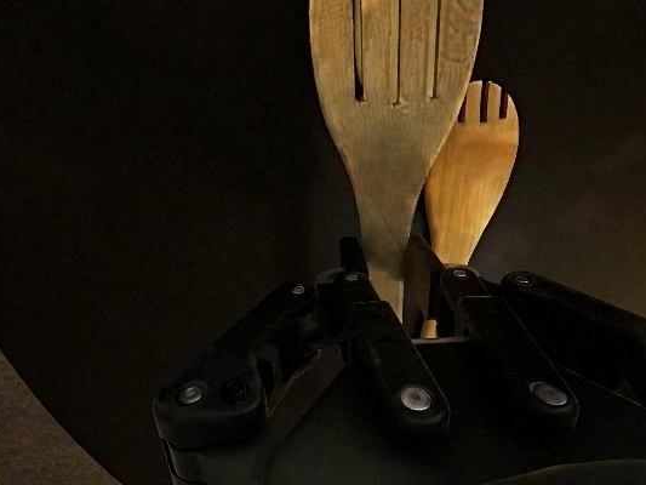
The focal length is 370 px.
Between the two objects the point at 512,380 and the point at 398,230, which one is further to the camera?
the point at 398,230

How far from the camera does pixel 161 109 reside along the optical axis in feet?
0.61

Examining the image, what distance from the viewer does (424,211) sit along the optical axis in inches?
9.23

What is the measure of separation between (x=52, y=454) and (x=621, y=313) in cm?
153.0

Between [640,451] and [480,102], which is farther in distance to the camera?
[480,102]

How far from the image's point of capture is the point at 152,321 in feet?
0.75

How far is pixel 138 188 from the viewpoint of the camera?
0.652ft

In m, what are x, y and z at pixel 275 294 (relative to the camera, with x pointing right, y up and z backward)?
(-0.015, -0.016, -0.116)

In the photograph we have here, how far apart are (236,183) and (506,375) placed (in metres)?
0.17

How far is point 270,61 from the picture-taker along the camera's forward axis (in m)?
0.19

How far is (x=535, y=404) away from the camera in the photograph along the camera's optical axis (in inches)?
2.68

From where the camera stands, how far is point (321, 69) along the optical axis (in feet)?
0.44

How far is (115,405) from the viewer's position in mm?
245

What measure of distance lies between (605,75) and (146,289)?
0.30 metres

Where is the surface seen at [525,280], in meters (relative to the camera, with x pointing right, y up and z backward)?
(0.064, -0.012, -0.118)

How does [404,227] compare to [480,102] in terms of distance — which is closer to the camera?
[404,227]

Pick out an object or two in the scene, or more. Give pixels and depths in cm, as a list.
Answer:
- light wooden slotted spatula [395, 133]: 14.2 cm

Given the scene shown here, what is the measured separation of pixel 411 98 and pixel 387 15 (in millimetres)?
29
